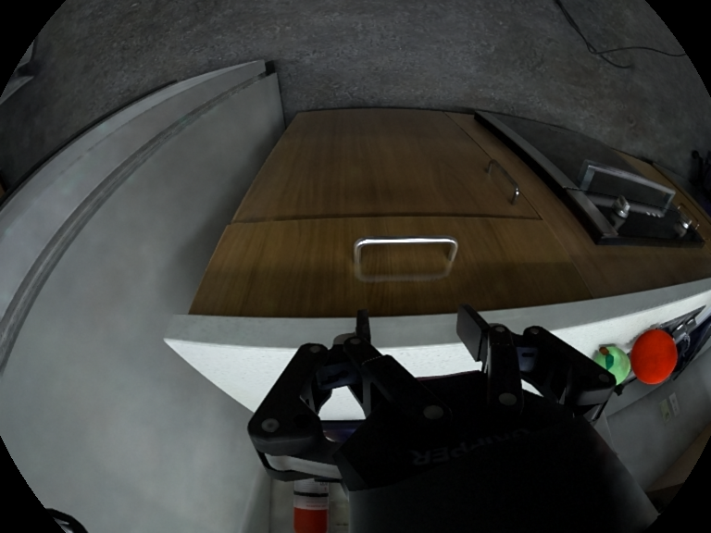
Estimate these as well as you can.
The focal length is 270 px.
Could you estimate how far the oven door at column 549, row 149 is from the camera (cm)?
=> That's 49.0 centimetres.
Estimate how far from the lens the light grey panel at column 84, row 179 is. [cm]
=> 15.5 centimetres, roughly.
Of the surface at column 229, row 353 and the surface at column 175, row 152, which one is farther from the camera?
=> The surface at column 175, row 152 is more distant.
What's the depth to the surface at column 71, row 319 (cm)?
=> About 14.1 centimetres from the camera.
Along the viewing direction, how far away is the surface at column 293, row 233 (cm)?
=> Roughly 31.7 centimetres from the viewpoint.
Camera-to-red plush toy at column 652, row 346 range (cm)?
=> Estimated at 20.8 centimetres.
